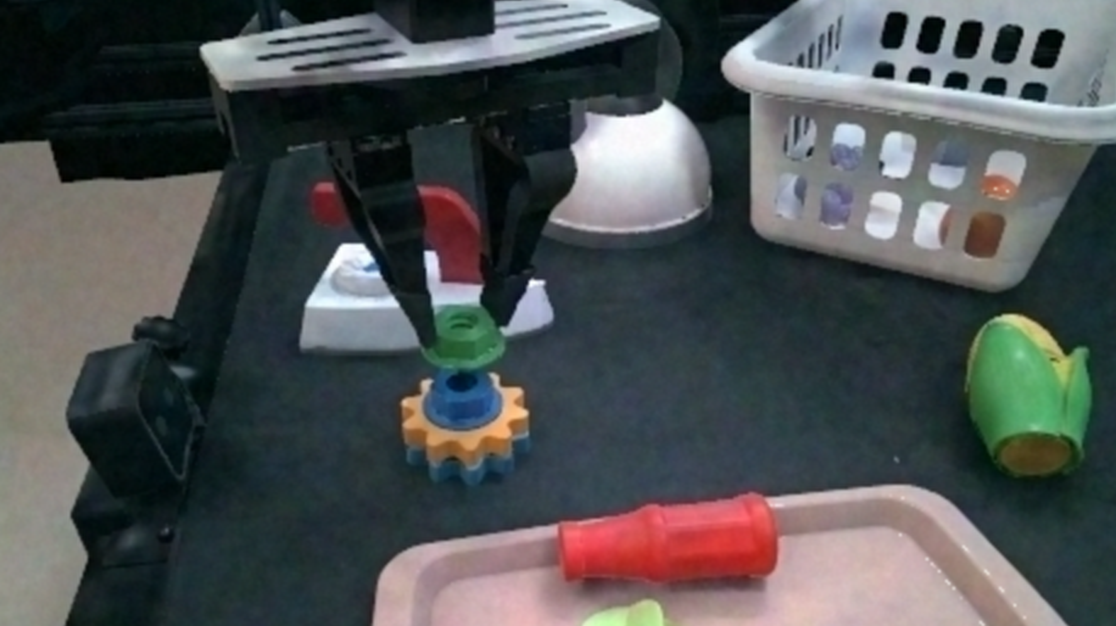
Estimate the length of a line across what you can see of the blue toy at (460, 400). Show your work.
Actual size ≈ 3.3 cm
Opposite edges: (424, 398), (503, 403)
Size in the image = √((503 - 424)² + (403 - 398)²) = 79 px
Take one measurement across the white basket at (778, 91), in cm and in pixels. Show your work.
Actual size ≈ 16.2 cm
Opposite edges: (750, 112), (1098, 143)
Size in the image = √((1098 - 750)² + (143 - 112)²) = 349 px
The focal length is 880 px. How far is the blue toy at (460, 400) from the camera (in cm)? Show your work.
Distance = focal length · actual size / size in the image = 880 · 3.3 / 79 = 36.8 cm
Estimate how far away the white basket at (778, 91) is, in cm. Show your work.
Distance = focal length · actual size / size in the image = 880 · 16.2 / 349 = 40.8 cm
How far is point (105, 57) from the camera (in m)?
0.815
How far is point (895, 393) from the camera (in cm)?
40.9
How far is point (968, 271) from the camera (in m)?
0.470
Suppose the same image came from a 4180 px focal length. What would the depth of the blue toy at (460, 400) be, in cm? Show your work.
Distance = focal length · actual size / size in the image = 4180 · 3.3 / 79 = 174.6 cm
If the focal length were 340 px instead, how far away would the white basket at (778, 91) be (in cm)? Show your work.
Distance = focal length · actual size / size in the image = 340 · 16.2 / 349 = 15.8 cm
